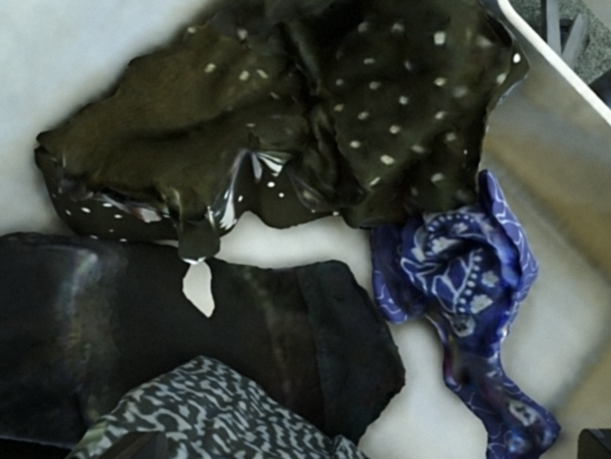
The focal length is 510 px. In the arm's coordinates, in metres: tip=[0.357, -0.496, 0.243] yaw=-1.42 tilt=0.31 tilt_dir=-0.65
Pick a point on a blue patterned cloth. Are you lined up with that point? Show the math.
Blue patterned cloth: pixel (492, 257)
Going straight down, the gripper lands at: (301, 380)
Offset right in the image ~ 0.086 m
Offset up in the image ~ 0.061 m
Image right, in the arm's axes = (cos(yaw), sin(yaw)) = (cos(-1.42), sin(-1.42)) = (0.150, -0.989)
Image up, in the arm's axes = (-sin(yaw), cos(yaw)) = (0.989, 0.150)
Move = offset right * image right + offset up * image up = 0.086 * (0.150, -0.989) + 0.061 * (0.989, 0.150) = (0.073, -0.076) m
New position = tip + move = (0.357, -0.496) + (0.073, -0.076) = (0.430, -0.572) m
Distance to move = sqrt(0.073**2 + (-0.076)**2) = 0.105 m
Lined up (within 0.02 m)? 0.105 >= 0.02, so no
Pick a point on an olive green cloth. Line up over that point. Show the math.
Olive green cloth: pixel (267, 108)
Going straight down, the gripper lands at: (301, 380)
Offset right in the image ~ -0.022 m
Offset up in the image ~ 0.130 m
Image right, in the arm's axes = (cos(yaw), sin(yaw)) = (cos(-1.42), sin(-1.42)) = (0.150, -0.989)
Image up, in the arm's axes = (-sin(yaw), cos(yaw)) = (0.989, 0.150)
Move = offset right * image right + offset up * image up = -0.022 * (0.150, -0.989) + 0.130 * (0.989, 0.150) = (0.125, 0.041) m
New position = tip + move = (0.357, -0.496) + (0.125, 0.041) = (0.482, -0.455) m
Distance to move = sqrt(0.125**2 + 0.041**2) = 0.132 m
Lined up already (within 0.02 m)? 0.132 >= 0.02, so no
